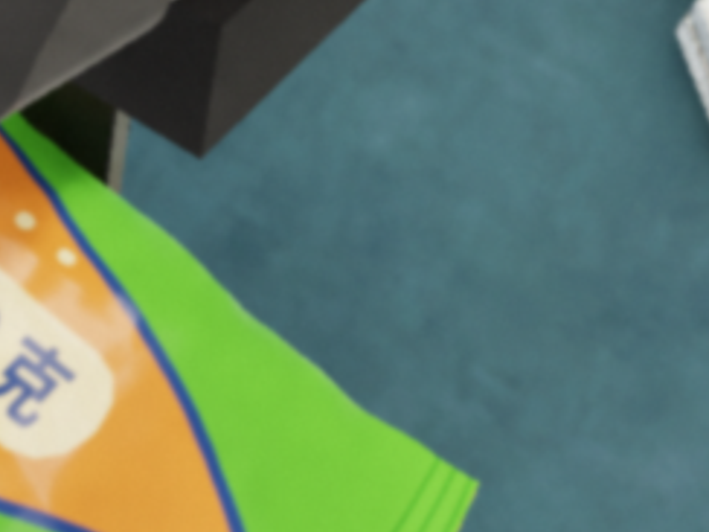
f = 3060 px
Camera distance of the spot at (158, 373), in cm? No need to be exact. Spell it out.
Fifty-four centimetres
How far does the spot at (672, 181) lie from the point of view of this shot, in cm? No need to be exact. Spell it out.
Seventy-four centimetres
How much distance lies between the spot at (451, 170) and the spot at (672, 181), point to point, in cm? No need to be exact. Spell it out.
Six centimetres
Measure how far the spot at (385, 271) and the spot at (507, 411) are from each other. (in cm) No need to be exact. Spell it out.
Four centimetres
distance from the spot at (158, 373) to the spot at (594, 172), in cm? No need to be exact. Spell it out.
Twenty-two centimetres
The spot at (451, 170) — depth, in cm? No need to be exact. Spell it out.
Seventy-two centimetres
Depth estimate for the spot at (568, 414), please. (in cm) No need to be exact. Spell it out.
Sixty-nine centimetres
